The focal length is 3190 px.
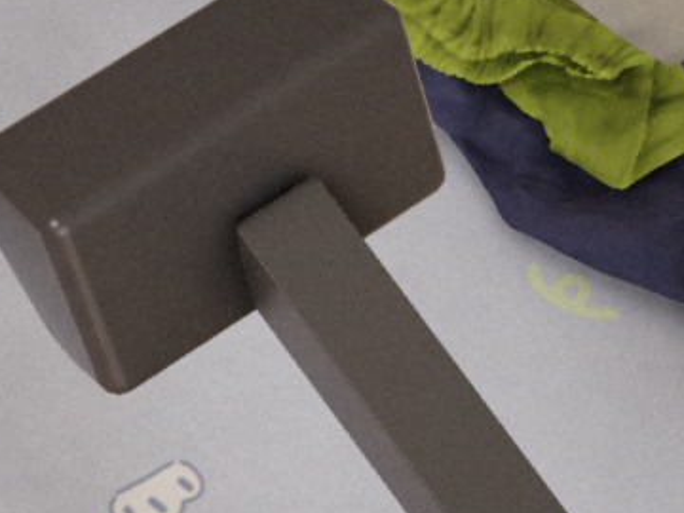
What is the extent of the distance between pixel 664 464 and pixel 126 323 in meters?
0.623

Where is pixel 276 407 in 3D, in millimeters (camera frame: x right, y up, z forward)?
(-35, -81, 1706)

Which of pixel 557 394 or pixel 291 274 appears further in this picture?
pixel 557 394

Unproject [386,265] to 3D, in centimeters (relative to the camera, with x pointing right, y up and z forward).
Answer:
(2.5, -0.5, 175.6)

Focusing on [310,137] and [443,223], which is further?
[443,223]

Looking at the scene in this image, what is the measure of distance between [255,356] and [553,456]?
0.172 meters

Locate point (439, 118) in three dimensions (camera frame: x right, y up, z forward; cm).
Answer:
(5.5, 7.7, 179.7)

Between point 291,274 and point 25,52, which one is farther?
point 25,52

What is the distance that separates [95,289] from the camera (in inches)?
43.09

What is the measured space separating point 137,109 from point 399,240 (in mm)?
670

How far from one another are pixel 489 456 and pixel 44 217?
17.3cm

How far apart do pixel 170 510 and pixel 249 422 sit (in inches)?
2.64

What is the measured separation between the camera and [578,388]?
170.5 centimetres

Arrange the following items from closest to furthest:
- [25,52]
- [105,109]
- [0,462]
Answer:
[105,109]
[0,462]
[25,52]

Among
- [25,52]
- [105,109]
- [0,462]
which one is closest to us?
[105,109]

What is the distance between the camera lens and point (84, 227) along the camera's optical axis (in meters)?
1.080

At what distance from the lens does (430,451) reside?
1097 mm

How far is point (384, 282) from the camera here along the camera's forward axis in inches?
43.85

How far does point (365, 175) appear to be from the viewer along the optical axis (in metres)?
1.144

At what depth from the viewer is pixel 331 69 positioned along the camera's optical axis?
111.4cm

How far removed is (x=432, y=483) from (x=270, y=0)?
0.595 feet

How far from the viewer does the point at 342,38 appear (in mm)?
1115

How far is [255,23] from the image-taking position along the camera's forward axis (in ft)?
3.690
